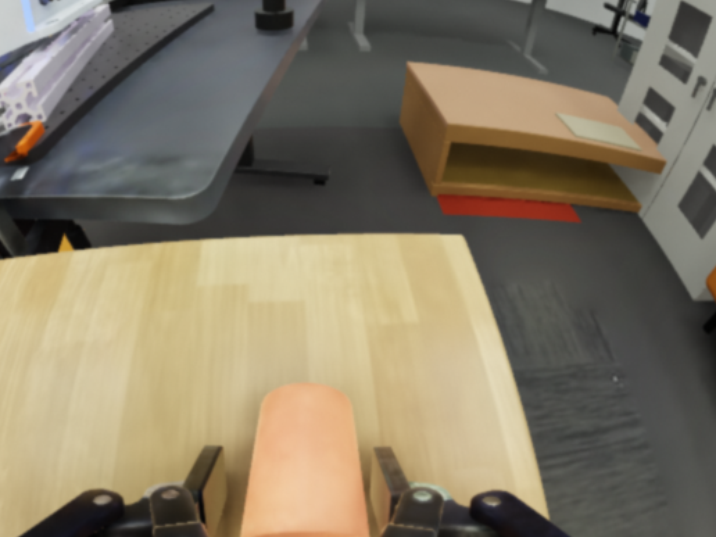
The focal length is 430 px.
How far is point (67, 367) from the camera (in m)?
0.185
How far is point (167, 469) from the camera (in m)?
0.159
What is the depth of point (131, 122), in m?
0.305
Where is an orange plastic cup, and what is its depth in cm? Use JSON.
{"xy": [289, 471], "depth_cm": 12.2}
